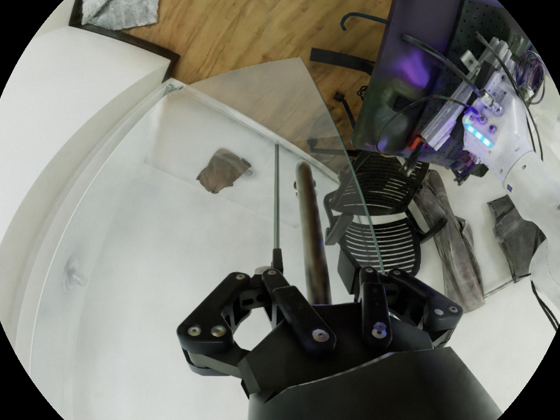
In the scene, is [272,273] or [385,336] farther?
[272,273]

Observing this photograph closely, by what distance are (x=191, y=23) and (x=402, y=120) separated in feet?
3.46

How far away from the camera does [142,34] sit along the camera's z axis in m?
0.65

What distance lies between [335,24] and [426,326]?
116.5 cm

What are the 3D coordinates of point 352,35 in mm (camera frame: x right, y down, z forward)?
(362, -874, 742)

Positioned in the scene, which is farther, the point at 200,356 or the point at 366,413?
the point at 200,356

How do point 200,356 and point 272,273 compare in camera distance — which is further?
point 272,273

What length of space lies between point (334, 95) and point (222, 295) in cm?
118.0

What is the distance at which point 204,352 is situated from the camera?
6.5 centimetres

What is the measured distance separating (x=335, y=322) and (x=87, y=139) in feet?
2.37

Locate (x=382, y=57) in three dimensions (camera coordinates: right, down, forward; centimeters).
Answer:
(18.9, -28.2, 28.0)

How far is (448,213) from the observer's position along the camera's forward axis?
0.80 metres

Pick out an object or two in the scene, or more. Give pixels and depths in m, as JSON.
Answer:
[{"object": "black chair", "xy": [376, 178], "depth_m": 0.926}]

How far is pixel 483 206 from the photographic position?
0.72 meters

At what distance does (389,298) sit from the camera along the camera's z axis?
4.49 inches

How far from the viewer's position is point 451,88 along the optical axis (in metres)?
0.29

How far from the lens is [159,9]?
0.56m

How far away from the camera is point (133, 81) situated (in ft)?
1.73
